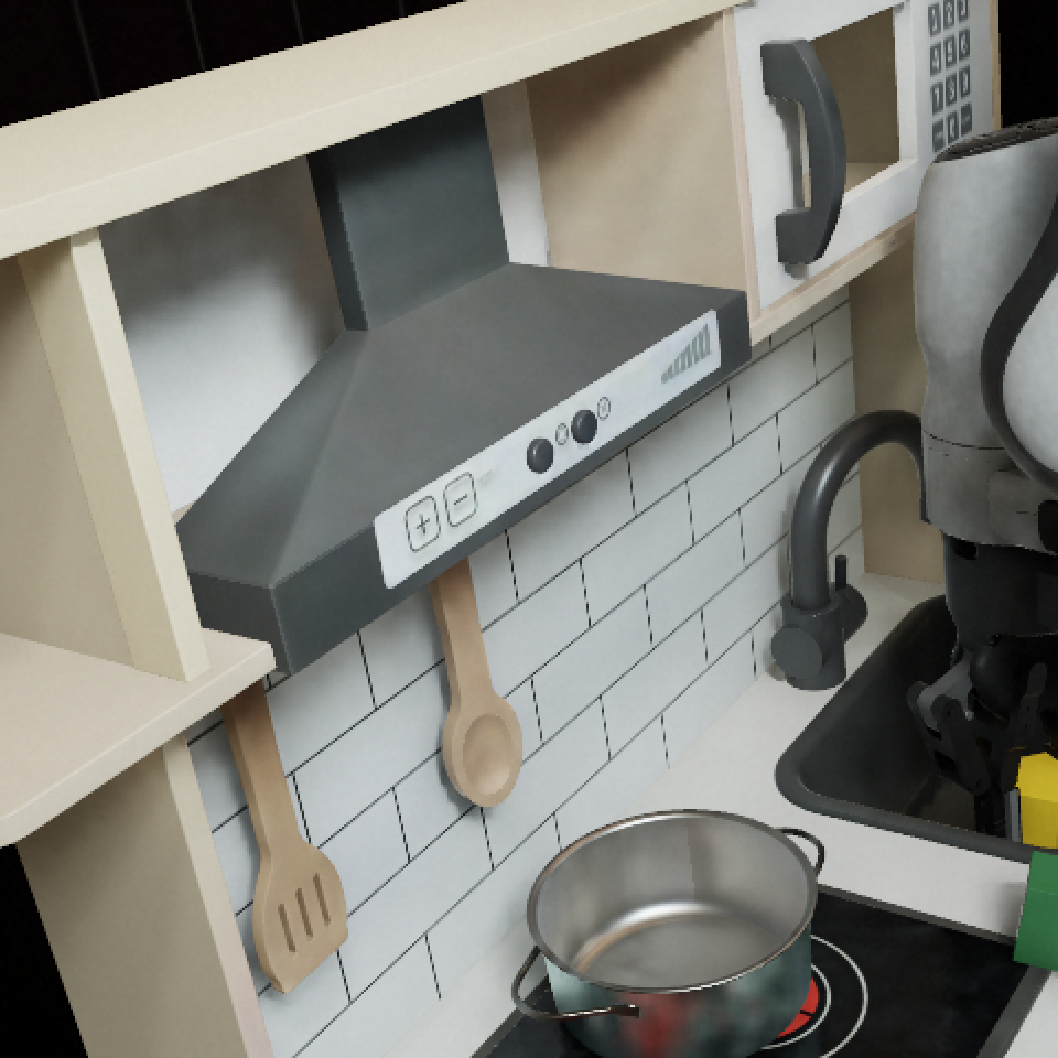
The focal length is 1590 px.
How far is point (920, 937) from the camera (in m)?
0.69
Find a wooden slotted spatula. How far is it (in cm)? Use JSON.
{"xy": [298, 871], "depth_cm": 58.1}
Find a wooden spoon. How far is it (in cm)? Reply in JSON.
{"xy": [472, 713], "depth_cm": 65.7}
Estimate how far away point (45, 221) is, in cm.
36.5
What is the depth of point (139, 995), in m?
0.52
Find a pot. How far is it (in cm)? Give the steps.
Position in the image: (649, 973)
Edge pixels: (527, 919), (811, 950)
Span in pixels = sqrt((811 - 527)^2 + (950 - 919)^2) = 286 px
Physical span: about 11.6 cm
Depth = focal length * physical span / span in pixels = 1590 * 11.6 / 286 = 64.5 cm
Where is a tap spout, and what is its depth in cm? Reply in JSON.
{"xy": [825, 483], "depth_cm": 86.0}
